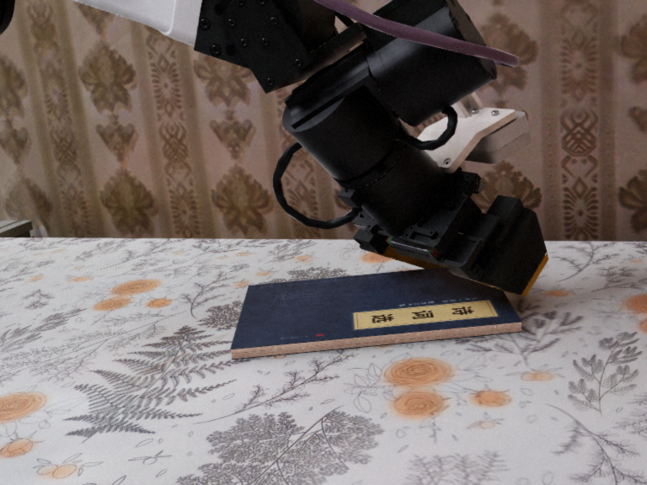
Q: Need the closer of the dark blue book at (350, 311) and the surface at (181, 479) to the camera.
A: The surface at (181, 479)
Q: Of the two, the surface at (265, 87) and the surface at (26, 272), which is closest to the camera?
A: The surface at (265, 87)
Q: closest to cam between the surface at (220, 448) and the surface at (235, 301)?
A: The surface at (220, 448)
Q: Tell me how far into the scene the surface at (227, 23) sits, measured from the camera. Write numbers in words.
A: Fifty-one centimetres
Q: Estimate the distance that separates the surface at (235, 301) and the dark blue book at (350, 311). Write numbers in words.
A: Eleven centimetres
Q: What's the distance from my viewpoint to the surface at (501, 231)? Write numbers in words.
A: Fifty-six centimetres
Q: Can you estimate how far the surface at (265, 87) is from the surface at (181, 479)? Write numbers in words.
A: Twenty-three centimetres
